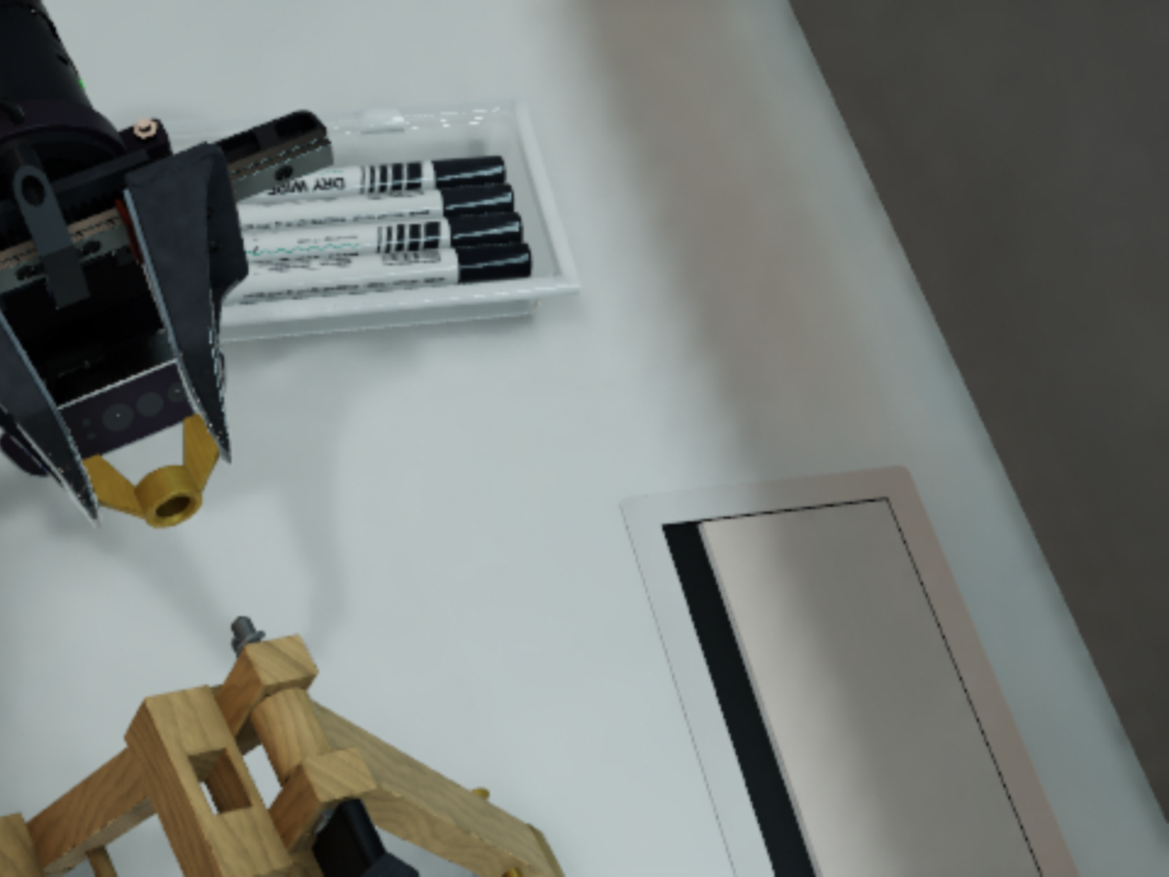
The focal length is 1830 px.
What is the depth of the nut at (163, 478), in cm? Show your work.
Physical size ≈ 3.3 cm
Opposite edges: (100, 504), (219, 456)
Apparent size = √((219 − 100)² + (504 − 456)²) = 128 px
Depth = focal length × physical size / apparent size = 1830 × 3.3 / 128 = 47.2 cm
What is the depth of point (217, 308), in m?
0.524
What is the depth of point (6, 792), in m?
0.605
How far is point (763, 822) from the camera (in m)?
0.624
